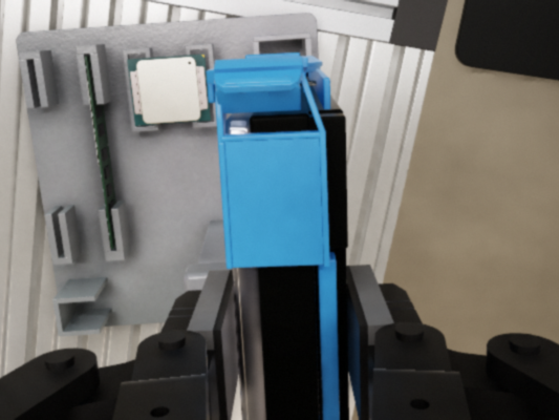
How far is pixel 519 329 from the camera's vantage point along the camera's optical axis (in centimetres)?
142.0

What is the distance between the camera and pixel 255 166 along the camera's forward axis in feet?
0.411

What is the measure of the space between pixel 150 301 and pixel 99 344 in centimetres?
5.9

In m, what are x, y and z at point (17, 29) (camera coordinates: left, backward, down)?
(0.182, -0.448, -0.125)

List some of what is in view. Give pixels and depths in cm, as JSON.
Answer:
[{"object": "blue drive caddy", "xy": [301, 150], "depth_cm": 12.4}, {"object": "green ram stick", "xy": [95, 113], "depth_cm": 43.6}, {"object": "processor chip", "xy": [174, 93], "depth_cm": 44.0}]

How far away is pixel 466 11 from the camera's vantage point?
4.014 feet

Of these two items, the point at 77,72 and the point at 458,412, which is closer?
the point at 458,412

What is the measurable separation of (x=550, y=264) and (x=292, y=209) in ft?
4.541

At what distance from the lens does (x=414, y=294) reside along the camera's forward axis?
4.570 ft

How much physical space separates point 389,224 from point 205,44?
0.622ft

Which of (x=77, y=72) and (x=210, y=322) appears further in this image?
(x=77, y=72)

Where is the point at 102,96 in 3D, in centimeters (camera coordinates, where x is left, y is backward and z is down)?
(11.9, -43.3, -7.6)

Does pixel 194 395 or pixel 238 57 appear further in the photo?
pixel 238 57

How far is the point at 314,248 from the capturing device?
0.424 ft

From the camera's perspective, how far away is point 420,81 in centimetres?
46.4

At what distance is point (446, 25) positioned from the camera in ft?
4.097

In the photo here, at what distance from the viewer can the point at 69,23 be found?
0.448 metres

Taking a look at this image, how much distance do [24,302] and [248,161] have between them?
0.430m
